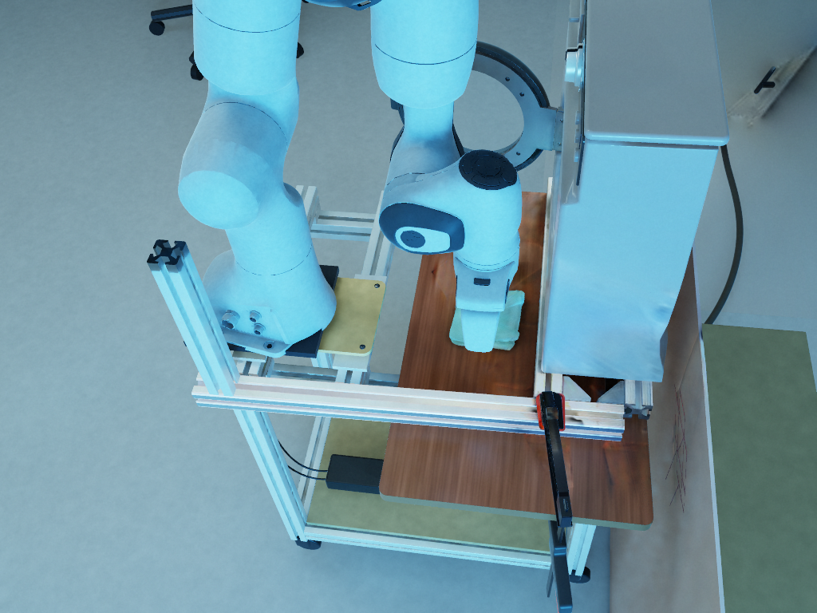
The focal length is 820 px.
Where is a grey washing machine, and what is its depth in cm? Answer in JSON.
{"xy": [621, 133], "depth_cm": 82.5}
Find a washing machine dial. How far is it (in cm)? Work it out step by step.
Pixel: (571, 62)
Edge pixels: (573, 82), (574, 47)
Size in pixels = √((574 - 573)² + (82 - 47)²) = 35 px
Real size ≈ 4.0 cm
Depth = focal length × real size / size in pixels = 820 × 4.0 / 35 = 93.7 cm
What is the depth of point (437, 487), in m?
1.126
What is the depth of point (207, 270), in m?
1.229
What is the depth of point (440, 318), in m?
1.305
